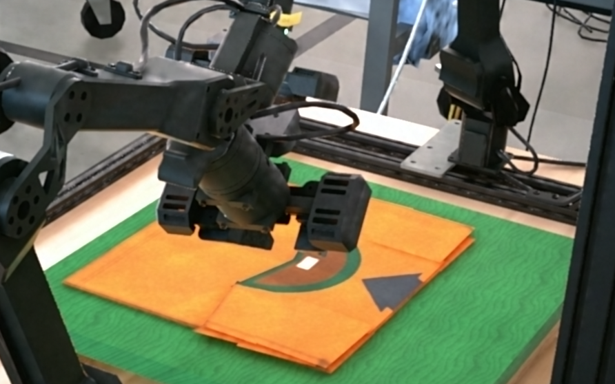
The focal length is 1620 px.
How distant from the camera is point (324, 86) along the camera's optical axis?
5.305 ft

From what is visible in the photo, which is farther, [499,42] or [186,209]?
[499,42]

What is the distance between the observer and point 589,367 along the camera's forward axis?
96.5 centimetres

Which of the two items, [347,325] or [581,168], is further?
[581,168]

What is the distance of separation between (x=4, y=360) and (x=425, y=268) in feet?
1.910

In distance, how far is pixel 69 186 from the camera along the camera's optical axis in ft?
6.042

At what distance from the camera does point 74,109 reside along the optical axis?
3.324 feet

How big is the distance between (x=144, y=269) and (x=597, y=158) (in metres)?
0.702

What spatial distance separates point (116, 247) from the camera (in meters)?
1.572

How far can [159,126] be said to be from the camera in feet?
3.698

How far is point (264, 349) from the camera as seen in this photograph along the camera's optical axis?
140.9cm

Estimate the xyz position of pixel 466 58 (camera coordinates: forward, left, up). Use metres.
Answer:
(1.868, -0.183, 0.153)

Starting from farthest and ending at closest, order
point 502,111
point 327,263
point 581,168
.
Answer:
point 581,168, point 502,111, point 327,263

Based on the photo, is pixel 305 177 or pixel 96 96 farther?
pixel 305 177

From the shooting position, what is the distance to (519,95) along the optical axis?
1.901 meters

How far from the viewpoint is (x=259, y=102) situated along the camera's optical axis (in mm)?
1217

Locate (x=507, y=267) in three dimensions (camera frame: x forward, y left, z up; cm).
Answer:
(161.1, -19.8, -7.5)

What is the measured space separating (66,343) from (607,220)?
1.250 ft

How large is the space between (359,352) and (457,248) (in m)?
0.238

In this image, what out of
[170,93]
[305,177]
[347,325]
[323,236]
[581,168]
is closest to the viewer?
[170,93]

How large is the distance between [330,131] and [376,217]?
1.262 ft

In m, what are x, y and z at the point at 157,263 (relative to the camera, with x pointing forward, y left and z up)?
(1.549, 0.143, -0.068)

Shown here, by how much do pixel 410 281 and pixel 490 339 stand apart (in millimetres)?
110
